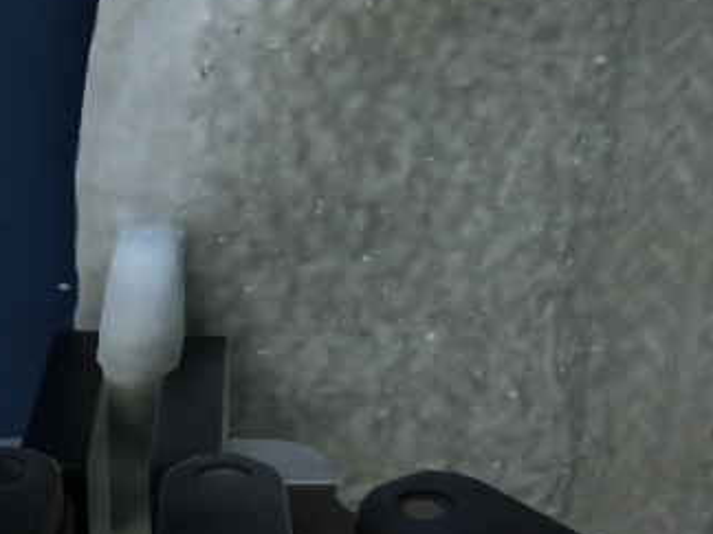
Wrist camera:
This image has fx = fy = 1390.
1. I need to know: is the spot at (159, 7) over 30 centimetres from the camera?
no
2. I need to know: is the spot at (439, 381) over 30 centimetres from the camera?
no
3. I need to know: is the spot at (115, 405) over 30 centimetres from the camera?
no
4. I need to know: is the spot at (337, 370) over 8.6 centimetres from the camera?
yes
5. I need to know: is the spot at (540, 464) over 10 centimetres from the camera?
yes
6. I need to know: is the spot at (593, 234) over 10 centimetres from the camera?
yes
